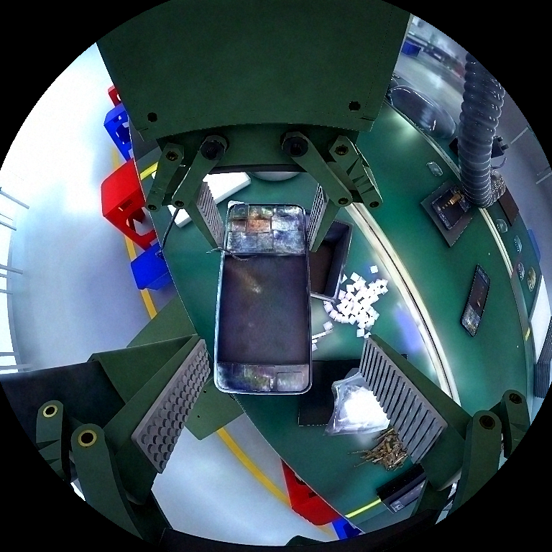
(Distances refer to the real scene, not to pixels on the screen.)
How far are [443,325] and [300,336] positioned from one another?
0.363 metres

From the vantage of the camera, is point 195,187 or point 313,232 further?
point 313,232

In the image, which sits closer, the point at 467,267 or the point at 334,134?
the point at 334,134

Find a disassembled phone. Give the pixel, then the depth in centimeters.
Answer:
[248, 282], 16.7 centimeters

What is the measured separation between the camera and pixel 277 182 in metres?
0.366

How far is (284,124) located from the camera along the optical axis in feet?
0.216

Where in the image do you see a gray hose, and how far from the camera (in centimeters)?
[476, 161], 21.7 centimeters

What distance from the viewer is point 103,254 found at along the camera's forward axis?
114.8cm

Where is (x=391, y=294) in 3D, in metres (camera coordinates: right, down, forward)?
(0.207, 0.033, 0.324)

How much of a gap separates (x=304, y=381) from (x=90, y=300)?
1725mm

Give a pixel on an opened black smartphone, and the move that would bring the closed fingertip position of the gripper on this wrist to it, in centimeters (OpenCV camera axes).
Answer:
(453, 211), offset (42.8, -19.8, 23.2)

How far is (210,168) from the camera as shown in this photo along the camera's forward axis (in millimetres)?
83

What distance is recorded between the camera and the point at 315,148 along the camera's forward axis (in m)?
0.075

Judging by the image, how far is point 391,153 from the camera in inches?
15.16

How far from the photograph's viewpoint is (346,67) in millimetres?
35

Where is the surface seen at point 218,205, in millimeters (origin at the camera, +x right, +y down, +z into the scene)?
(-110, -134, 360)

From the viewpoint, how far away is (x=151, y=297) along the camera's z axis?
108.5cm

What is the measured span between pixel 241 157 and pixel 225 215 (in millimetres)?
289

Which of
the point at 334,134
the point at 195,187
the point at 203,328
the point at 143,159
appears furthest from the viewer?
the point at 143,159

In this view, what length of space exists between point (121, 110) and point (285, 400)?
196.0 centimetres
